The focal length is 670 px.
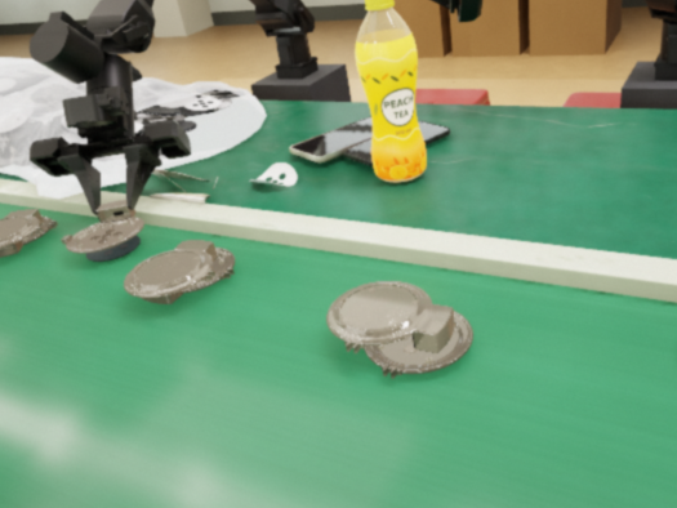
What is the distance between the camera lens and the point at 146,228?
851 millimetres

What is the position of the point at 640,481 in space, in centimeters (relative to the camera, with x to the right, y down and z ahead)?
(18.6, 14.1, 40.3)

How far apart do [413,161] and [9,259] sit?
1.665 feet

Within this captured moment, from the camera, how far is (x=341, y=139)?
0.940 meters

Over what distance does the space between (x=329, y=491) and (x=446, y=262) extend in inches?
11.03

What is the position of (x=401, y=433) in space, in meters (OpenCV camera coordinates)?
(0.045, 0.128, 0.473)

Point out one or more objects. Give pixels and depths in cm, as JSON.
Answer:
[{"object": "black phone", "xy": [325, 151], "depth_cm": 90.6}, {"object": "round plastic housing", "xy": [108, 228], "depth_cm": 83.0}, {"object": "grey-brown metallic component", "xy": [10, 228], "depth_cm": 84.8}]

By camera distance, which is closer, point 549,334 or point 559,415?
point 559,415

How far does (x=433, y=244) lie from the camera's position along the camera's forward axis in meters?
0.662

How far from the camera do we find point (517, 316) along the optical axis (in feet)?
1.861

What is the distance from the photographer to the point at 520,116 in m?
0.943

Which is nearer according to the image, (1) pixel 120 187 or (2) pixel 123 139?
(2) pixel 123 139

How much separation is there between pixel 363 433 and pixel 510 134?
54.6 cm

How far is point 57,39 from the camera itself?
2.607 ft

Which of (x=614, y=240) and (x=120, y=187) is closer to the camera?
(x=614, y=240)

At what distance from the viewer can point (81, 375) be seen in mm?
600

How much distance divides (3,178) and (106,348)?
575 mm

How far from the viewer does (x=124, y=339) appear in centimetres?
63.9
